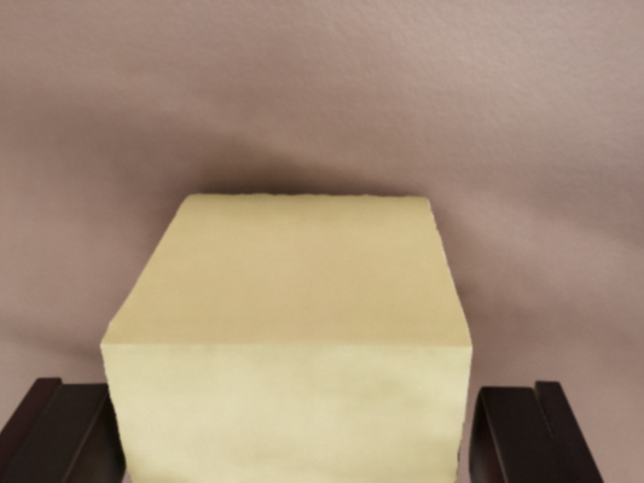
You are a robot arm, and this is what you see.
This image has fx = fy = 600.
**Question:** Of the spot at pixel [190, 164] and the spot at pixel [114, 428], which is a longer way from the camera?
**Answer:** the spot at pixel [190, 164]

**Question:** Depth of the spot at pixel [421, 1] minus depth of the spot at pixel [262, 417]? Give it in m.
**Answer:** around 0.024 m

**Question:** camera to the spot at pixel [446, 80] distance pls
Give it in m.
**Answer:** around 0.134 m

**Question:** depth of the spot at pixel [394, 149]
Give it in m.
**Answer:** around 0.141 m

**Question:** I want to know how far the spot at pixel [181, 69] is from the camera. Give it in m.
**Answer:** around 0.134 m

